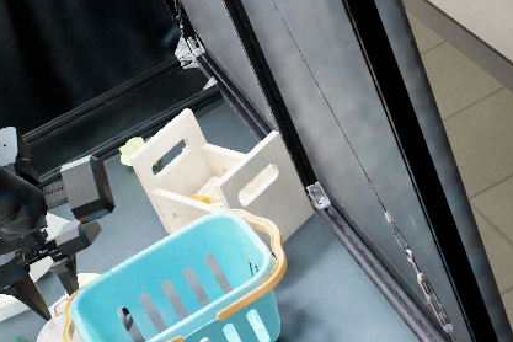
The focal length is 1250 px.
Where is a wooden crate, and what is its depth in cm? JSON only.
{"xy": [268, 186], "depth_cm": 165.8}
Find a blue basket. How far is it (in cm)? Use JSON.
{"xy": [239, 331], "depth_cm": 149.9}
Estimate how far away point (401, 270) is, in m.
1.49
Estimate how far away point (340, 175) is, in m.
1.55
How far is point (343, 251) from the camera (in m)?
1.65
